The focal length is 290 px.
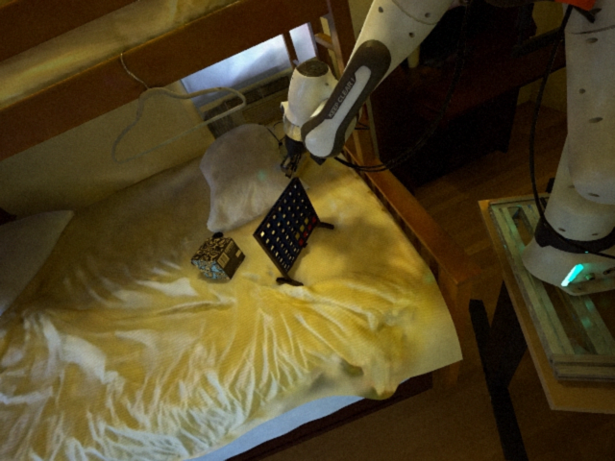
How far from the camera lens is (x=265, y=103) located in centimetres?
190.2

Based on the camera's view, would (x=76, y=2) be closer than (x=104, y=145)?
Yes

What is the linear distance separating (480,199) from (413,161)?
52.1 cm

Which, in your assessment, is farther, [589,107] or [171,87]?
[171,87]

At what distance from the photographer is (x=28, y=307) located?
1287 mm

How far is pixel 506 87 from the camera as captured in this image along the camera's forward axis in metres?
1.374

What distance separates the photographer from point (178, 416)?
84.4 centimetres

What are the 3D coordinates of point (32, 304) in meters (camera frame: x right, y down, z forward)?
(-1.216, 0.329, 1.295)

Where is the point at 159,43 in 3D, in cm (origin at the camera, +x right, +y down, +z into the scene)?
(-37.2, -46.9, 73.5)

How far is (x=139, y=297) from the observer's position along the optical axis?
1159 millimetres

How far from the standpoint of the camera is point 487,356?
1.165m

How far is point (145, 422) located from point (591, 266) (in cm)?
117.6

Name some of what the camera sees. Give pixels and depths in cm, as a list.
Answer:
- patterned cube box (221, 252): 104.1 cm
- white pillow (253, 176): 126.9 cm
- clothes hanger (143, 98): 79.2 cm

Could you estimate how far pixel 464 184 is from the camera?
6.928ft

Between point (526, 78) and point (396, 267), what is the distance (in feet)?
4.057

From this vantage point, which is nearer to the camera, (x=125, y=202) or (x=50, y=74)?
(x=50, y=74)

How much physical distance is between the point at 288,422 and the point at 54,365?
0.851 metres

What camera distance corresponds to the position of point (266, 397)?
866mm
